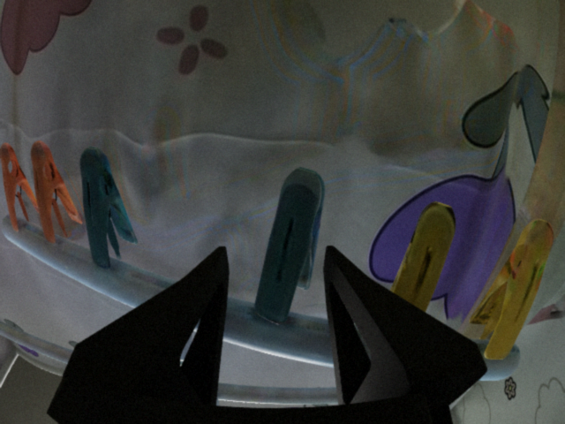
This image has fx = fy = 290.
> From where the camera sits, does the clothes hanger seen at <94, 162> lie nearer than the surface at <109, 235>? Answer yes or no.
Yes
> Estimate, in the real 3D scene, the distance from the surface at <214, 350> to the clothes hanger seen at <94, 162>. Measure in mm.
Around 97 mm
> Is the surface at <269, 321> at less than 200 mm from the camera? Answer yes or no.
Yes
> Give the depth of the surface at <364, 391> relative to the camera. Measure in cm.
Around 6.3 cm
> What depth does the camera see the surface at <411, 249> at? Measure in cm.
Around 9.7 cm
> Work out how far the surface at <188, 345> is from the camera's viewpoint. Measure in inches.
Around 5.8 in
